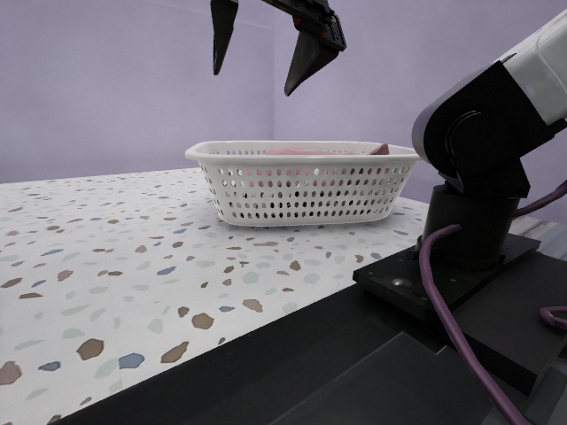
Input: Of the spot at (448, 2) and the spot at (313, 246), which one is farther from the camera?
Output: The spot at (448, 2)
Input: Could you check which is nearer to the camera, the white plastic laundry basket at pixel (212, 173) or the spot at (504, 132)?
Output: The spot at (504, 132)
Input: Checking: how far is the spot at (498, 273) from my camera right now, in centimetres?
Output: 22.4 centimetres
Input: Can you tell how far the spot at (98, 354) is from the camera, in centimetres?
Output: 17.3 centimetres
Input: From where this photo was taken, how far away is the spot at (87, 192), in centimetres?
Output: 54.4 centimetres
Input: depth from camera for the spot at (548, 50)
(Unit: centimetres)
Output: 16.8 centimetres
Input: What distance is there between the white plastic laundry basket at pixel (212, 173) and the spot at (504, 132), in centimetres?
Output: 28.2 centimetres
